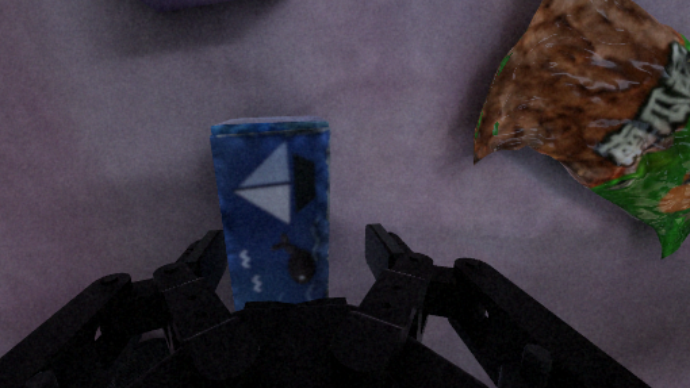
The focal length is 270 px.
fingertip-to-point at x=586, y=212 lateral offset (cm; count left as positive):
-20.5
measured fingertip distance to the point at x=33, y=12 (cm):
17.9
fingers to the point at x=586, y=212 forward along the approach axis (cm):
3.7
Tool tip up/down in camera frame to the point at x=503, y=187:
up
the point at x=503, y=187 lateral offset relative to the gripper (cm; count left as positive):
-14.0
